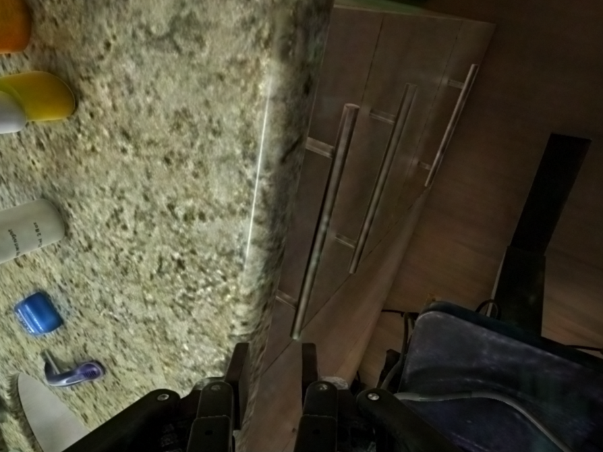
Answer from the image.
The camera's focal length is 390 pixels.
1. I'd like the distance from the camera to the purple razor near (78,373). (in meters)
0.39m from the camera.
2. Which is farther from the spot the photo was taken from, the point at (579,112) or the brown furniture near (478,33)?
The point at (579,112) is more distant.
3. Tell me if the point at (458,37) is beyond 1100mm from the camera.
no
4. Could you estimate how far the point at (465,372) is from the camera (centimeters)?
That's 31cm.
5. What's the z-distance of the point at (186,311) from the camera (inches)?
Its depth is about 11in.
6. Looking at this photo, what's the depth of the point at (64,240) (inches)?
Roughly 13in from the viewpoint.
